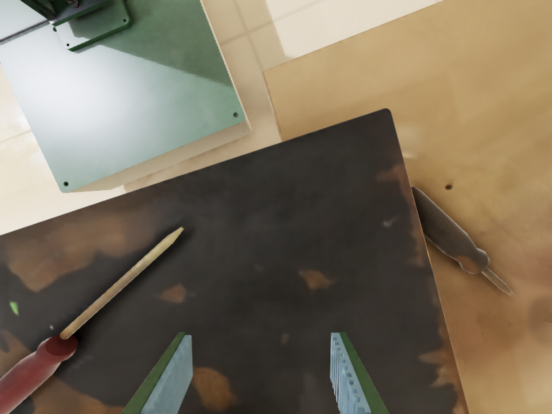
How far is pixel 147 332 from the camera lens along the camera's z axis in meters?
0.20

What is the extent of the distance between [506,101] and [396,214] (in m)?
0.14

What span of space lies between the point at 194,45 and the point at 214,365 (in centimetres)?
69.8

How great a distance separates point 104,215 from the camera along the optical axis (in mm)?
187

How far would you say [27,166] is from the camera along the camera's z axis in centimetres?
92.4

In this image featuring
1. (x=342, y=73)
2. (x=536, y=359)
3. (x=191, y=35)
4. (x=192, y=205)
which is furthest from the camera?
(x=191, y=35)

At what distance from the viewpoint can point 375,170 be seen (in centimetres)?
18.4

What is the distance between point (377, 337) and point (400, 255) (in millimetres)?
63

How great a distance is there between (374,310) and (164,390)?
0.15m

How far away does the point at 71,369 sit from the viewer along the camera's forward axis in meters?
0.20

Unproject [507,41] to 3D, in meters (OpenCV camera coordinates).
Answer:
(0.179, -0.128, 0.209)

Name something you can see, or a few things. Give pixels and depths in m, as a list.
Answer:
- dark red screwdriver (14, 383): 0.174 m

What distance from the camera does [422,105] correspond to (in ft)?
0.70

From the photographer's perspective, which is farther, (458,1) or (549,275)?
(549,275)

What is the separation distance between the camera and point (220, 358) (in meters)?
0.20

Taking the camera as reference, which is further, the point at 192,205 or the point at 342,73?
the point at 342,73

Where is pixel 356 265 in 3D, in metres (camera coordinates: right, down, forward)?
(0.057, 0.041, 0.191)

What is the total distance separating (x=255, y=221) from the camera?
18.8 centimetres
